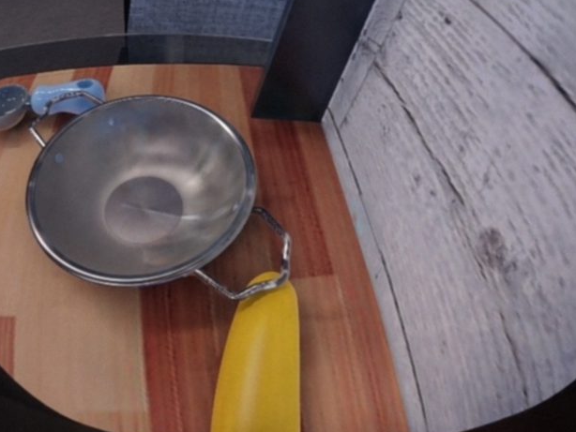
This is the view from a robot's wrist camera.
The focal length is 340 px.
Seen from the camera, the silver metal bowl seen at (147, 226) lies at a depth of 14.5 centimeters.
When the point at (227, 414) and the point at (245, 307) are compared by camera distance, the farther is the point at (245, 307).
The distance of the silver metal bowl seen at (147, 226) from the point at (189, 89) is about 10.2 centimeters.
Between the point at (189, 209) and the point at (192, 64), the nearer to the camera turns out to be the point at (189, 209).
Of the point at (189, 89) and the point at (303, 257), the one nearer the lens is the point at (303, 257).
